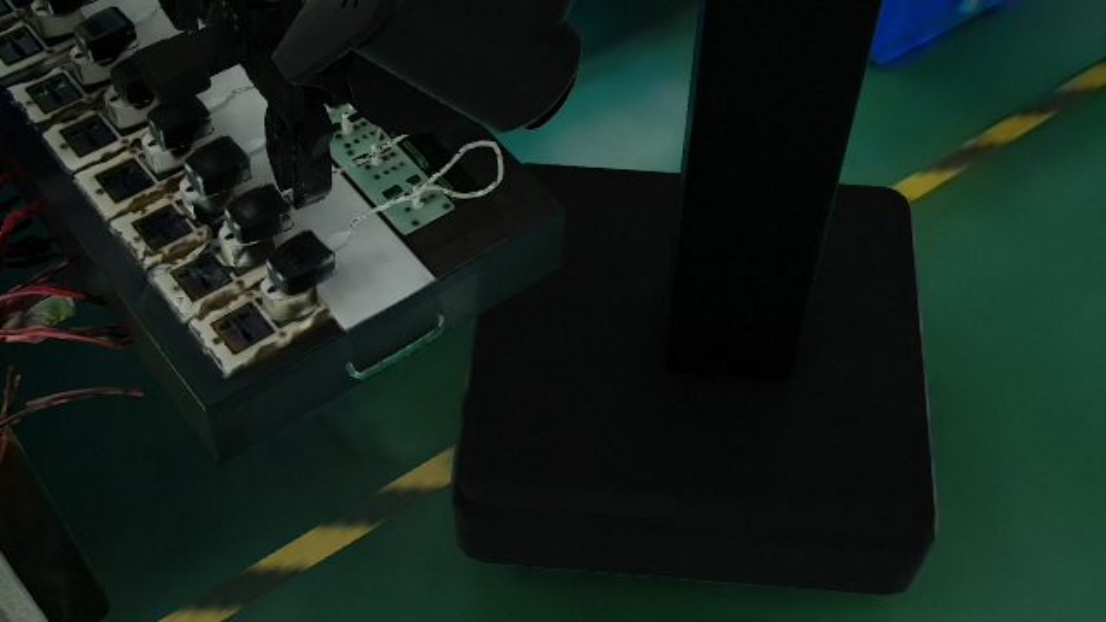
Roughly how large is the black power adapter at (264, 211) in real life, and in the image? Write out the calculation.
Real span ~ 5.5 cm
Edge pixels: (228, 227), (286, 202)
Span in the image = sqrt((286 - 228)**2 + (227 - 202)**2) = 63 px
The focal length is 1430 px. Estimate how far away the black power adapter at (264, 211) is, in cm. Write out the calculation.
Distance = focal length * real span / span in the image = 1430 * 5.5 / 63 = 124.8 cm
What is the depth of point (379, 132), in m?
1.349
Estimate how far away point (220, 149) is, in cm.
128.5
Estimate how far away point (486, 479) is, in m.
1.738
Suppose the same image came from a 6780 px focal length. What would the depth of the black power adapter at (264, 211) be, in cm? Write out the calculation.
Distance = focal length * real span / span in the image = 6780 * 5.5 / 63 = 591.9 cm
